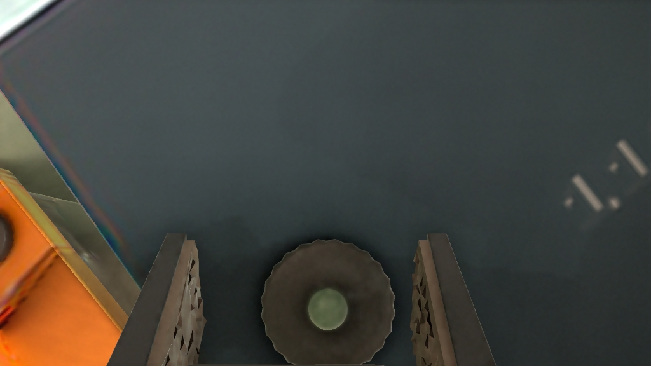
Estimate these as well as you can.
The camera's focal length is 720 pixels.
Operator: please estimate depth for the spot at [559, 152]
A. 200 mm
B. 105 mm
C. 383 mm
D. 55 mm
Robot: A
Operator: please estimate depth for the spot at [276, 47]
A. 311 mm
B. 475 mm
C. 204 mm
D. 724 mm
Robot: C
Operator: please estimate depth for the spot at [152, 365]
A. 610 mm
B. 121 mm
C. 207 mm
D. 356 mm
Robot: B
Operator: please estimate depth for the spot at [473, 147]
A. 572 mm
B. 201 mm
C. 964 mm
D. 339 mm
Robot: B
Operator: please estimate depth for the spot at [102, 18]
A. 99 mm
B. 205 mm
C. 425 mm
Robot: B
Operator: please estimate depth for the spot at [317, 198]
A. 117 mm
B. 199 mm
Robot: B
